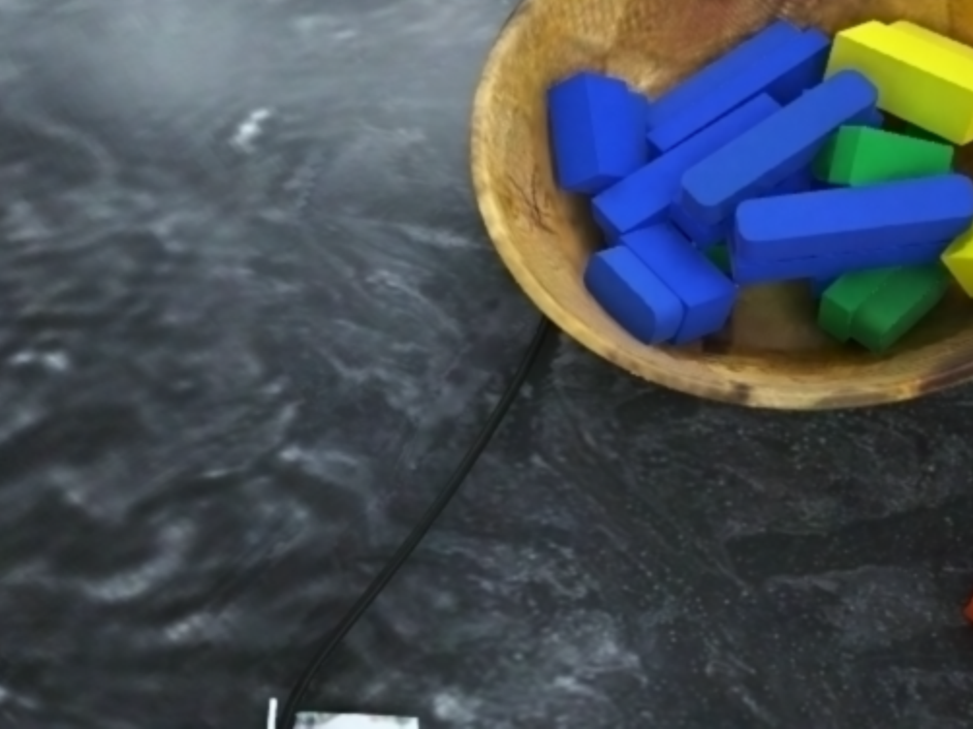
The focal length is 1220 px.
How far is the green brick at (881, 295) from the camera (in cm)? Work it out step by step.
Actual size: about 5.9 cm
Edge pixels: (835, 337), (919, 263)
Apparent size = sqrt((919 - 835)^2 + (337 - 263)^2) = 112 px
Distance from the camera = focal length * actual size / apparent size = 1220 * 5.9 / 112 = 64.3 cm
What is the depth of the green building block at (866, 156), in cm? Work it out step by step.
Actual size: about 7.3 cm
Edge pixels: (814, 156), (951, 156)
Apparent size = 951 - 814 = 137 px
Distance from the camera = focal length * actual size / apparent size = 1220 * 7.3 / 137 = 65.0 cm
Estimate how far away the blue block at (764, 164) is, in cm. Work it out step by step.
Actual size: about 13.2 cm
Edge pixels: (676, 223), (877, 90)
Apparent size = sqrt((877 - 676)^2 + (223 - 90)^2) = 241 px
Distance from the camera = focal length * actual size / apparent size = 1220 * 13.2 / 241 = 66.8 cm
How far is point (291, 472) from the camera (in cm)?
71.3
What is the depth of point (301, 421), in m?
0.727
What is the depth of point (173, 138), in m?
0.840
